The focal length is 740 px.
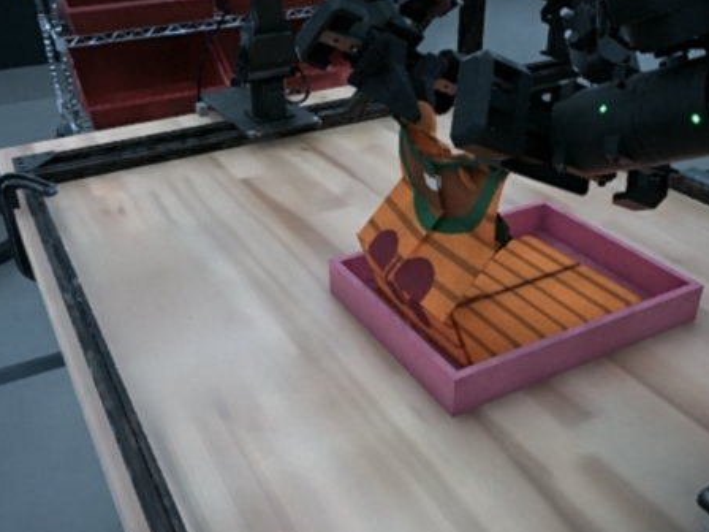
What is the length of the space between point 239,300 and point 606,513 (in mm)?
403

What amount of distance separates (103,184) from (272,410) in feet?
1.796

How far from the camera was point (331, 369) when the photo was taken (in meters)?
0.657

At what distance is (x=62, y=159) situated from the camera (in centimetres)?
106.6

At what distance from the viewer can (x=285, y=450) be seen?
1.874ft

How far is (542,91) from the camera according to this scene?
1.369 metres

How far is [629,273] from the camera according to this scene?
76.3 cm

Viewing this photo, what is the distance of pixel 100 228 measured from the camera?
903 mm

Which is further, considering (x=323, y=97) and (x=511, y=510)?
(x=323, y=97)

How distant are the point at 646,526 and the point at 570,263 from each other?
331 mm

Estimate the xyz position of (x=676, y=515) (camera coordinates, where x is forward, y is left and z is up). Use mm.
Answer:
(513, -221, -171)

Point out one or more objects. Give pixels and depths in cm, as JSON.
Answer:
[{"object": "box", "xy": [553, 227], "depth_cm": 84.8}]

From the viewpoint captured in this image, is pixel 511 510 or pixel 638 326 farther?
pixel 638 326

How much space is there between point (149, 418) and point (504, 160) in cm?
34.8

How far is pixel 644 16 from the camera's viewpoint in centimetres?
39.6

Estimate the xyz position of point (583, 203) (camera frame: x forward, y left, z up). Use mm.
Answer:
(940, -288, 79)

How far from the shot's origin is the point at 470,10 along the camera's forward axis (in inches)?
48.35

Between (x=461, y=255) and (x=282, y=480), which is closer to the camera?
(x=282, y=480)
